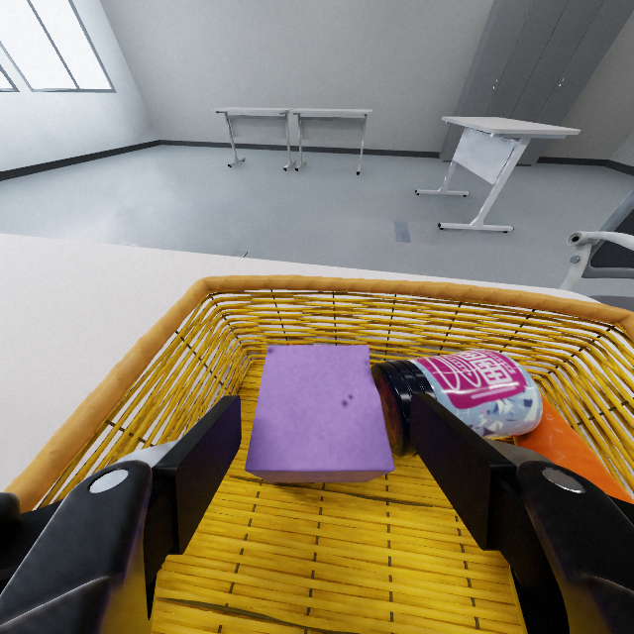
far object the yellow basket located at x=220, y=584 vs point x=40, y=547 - The yellow basket located at x=220, y=584
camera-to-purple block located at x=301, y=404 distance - 3.7 inches
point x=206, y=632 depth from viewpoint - 3.4 inches
